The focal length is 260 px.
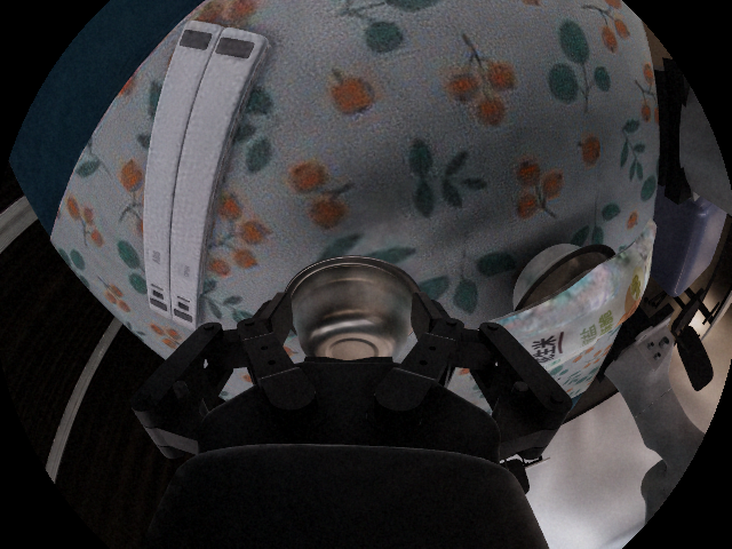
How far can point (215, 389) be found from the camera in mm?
87

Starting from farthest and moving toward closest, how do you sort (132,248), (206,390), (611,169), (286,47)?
(132,248)
(611,169)
(286,47)
(206,390)

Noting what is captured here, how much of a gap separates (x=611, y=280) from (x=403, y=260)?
16.4cm

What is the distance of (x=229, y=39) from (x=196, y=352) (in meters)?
0.160

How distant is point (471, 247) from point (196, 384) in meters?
0.202

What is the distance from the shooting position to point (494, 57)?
108 millimetres

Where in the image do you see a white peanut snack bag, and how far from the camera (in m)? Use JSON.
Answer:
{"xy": [582, 302], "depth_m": 0.133}

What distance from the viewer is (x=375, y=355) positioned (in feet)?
0.674

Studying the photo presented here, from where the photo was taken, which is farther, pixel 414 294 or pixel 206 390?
pixel 414 294

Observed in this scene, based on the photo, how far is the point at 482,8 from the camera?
8.7cm

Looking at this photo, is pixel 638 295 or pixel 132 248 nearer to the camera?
pixel 638 295

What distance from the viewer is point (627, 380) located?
1.005 feet

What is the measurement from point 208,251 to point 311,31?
181 millimetres

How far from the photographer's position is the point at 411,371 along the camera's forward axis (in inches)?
2.76

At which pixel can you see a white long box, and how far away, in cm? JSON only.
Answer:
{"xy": [173, 193], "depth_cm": 14.1}

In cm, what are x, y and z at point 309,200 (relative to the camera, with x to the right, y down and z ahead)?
(-3.9, -5.1, 17.0)

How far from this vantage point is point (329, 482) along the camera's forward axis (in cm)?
2.1

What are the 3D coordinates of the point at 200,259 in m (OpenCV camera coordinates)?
(-0.132, -0.012, 0.177)

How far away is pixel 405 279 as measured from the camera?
213 mm
